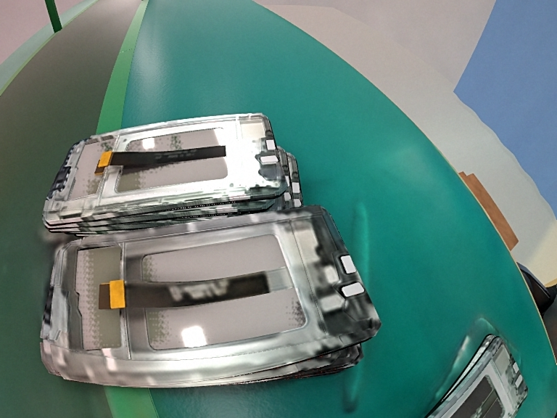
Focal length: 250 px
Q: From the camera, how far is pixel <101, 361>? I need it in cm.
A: 7.7
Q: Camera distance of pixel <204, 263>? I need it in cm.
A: 11.0
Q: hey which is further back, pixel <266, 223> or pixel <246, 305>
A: pixel <266, 223>
